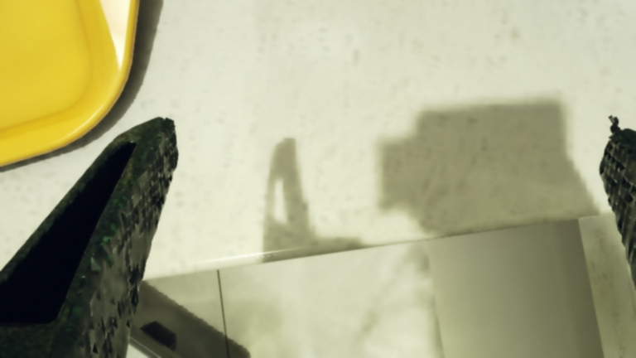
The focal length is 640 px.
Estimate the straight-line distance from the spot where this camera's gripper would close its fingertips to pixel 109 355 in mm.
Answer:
61

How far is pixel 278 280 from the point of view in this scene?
3.456ft

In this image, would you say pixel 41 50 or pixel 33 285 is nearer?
pixel 33 285

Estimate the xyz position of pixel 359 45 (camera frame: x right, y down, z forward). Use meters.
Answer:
(0.015, -0.047, 0.226)

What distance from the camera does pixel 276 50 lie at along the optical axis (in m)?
0.228

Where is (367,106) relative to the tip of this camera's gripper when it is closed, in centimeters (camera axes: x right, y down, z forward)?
(0.4, -2.2, 10.2)

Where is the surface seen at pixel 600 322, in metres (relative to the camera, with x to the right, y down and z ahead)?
(0.110, 0.056, 0.247)

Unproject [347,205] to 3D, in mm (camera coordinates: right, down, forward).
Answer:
(10, 9, 220)

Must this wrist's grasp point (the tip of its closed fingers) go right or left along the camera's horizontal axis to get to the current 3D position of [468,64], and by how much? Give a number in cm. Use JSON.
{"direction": "right", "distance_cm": 4.0}

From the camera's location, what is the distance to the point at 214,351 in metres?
1.046

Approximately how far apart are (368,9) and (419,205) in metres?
0.072

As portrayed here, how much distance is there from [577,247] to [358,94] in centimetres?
16.3

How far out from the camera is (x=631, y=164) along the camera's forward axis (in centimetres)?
10.8

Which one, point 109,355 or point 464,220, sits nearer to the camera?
point 109,355

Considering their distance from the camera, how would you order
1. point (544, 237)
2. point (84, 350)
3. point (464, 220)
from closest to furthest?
point (84, 350) < point (464, 220) < point (544, 237)

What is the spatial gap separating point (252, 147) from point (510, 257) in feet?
0.948

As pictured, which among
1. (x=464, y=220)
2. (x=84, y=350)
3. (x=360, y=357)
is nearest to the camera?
(x=84, y=350)

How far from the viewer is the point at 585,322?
0.323 metres

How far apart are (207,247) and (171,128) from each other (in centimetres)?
10.8

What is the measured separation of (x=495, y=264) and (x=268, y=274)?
1.970ft

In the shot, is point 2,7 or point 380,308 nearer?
point 2,7

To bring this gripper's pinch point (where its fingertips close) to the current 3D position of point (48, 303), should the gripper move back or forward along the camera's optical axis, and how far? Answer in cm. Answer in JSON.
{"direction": "back", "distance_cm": 2.8}

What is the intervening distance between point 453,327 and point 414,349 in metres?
0.262

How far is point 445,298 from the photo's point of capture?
820 millimetres

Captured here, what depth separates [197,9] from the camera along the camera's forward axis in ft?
0.757

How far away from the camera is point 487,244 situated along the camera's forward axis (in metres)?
0.525

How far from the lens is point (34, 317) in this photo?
0.091 meters
